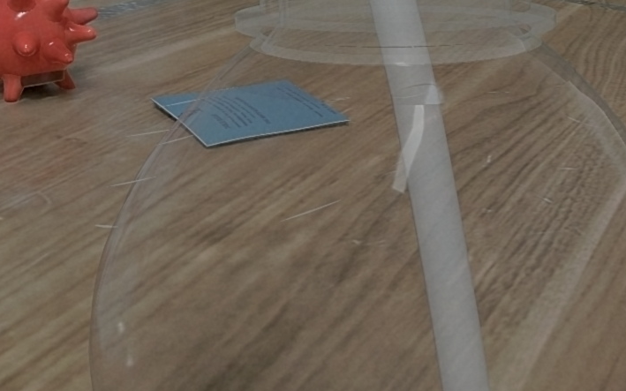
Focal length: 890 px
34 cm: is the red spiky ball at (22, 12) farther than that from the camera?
yes
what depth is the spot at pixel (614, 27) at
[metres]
0.668 m
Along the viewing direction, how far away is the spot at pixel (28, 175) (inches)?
14.6 in
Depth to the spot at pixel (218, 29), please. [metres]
0.598 m
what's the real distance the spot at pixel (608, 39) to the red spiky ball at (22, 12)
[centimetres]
40.5 cm
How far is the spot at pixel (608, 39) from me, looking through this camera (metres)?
0.633 m
